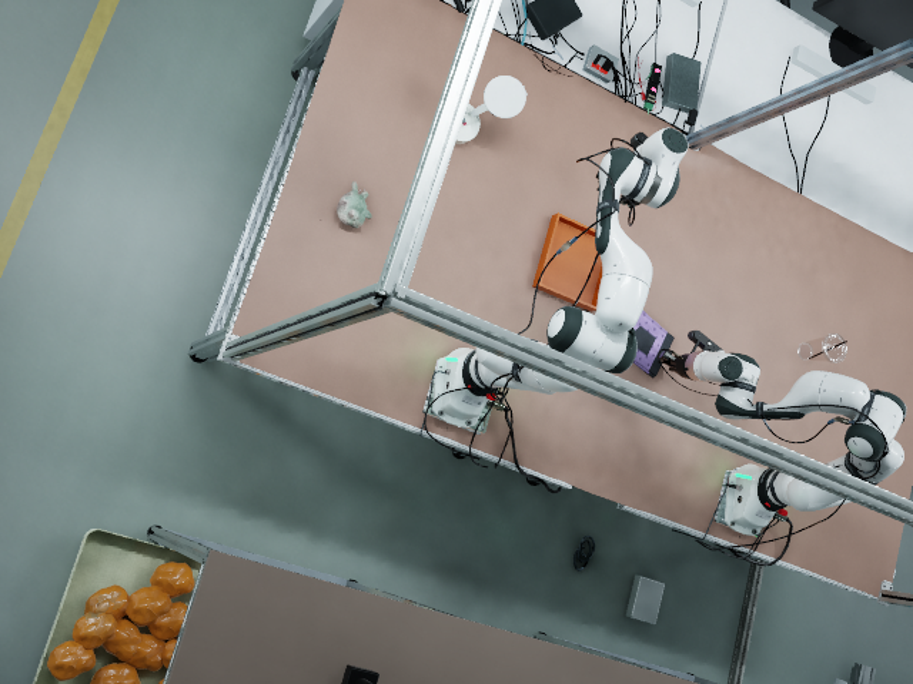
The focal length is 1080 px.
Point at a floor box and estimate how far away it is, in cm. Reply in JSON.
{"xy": [636, 606], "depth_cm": 408.2}
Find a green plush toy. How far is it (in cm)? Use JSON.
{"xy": [351, 205], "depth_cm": 294.3}
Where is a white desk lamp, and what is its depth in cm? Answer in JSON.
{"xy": [509, 93], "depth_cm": 299.9}
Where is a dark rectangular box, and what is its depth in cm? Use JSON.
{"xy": [678, 67], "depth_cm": 347.8}
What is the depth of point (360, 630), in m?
2.726
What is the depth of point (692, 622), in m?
4.233
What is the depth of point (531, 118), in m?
3.272
